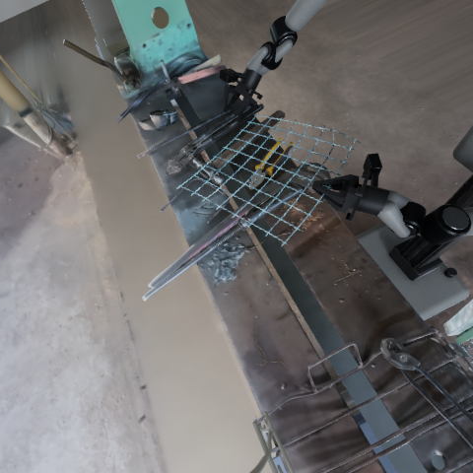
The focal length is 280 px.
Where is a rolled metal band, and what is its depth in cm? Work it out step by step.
Pixel: (164, 117)
Endpoints: (152, 121), (177, 113)
Span in pixels = sqrt((177 - 152)^2 + (121 - 113)^2) = 26 px
Physical span: about 8.9 cm
Distance from the camera = focal length * physical span / span in pixels = 280 * 8.9 / 26 = 95.8 cm
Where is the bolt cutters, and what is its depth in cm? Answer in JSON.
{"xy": [171, 169], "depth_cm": 87.0}
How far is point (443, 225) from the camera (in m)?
0.506
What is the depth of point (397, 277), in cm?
127.8
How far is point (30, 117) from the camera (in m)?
2.075
